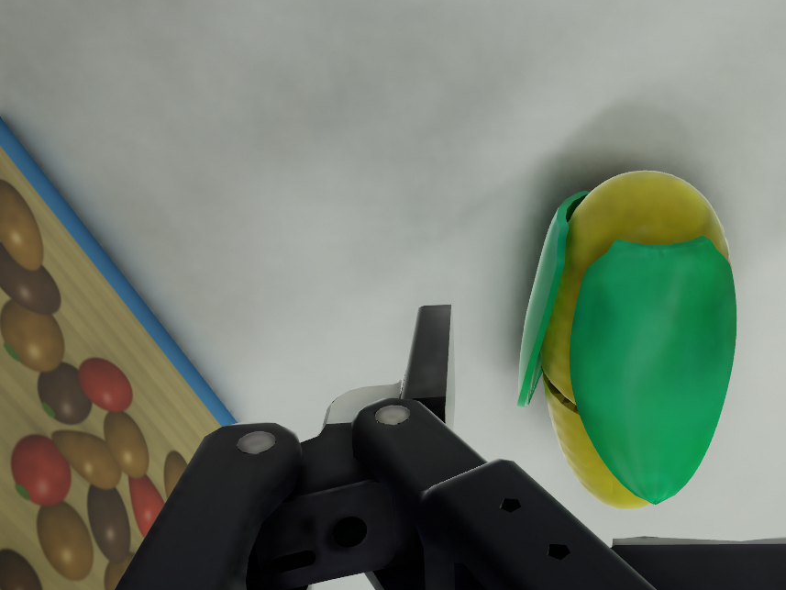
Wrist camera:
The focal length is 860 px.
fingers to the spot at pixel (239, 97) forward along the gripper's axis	2.0 centimetres.
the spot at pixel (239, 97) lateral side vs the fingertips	Left.
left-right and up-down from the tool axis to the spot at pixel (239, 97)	Left by 8.1 centimetres; up by 4.3 centimetres.
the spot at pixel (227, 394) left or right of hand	Left.
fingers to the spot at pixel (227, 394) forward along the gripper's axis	3.4 centimetres.
